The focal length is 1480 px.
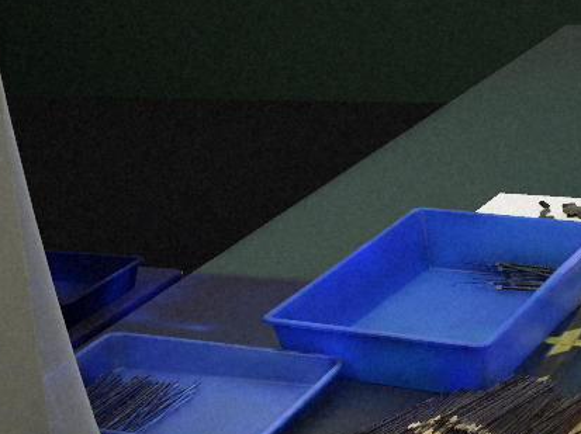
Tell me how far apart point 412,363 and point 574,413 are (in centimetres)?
18.6

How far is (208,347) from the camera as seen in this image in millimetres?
1596

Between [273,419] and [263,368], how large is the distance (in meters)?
0.10

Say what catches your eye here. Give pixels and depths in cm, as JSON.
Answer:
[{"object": "large blue bin", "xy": [415, 346], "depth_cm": 148.9}]

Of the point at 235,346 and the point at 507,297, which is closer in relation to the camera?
the point at 235,346

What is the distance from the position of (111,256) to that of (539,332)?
0.60m

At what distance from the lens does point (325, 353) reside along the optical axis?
155.1cm

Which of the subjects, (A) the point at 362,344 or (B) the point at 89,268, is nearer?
(A) the point at 362,344

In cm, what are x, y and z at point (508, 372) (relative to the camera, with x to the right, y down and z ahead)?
(22.5, 16.1, 152.0)

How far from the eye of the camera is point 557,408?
141.0 centimetres

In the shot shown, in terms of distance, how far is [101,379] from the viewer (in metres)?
1.59

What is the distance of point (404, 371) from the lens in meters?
1.51

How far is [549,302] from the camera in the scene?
160.6cm

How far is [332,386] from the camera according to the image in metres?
1.53

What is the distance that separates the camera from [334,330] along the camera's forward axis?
1.52 m

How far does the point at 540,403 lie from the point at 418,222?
0.49 meters

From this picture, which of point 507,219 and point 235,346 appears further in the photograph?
point 507,219

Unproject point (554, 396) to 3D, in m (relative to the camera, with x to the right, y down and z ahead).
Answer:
(0.257, 0.175, 1.431)
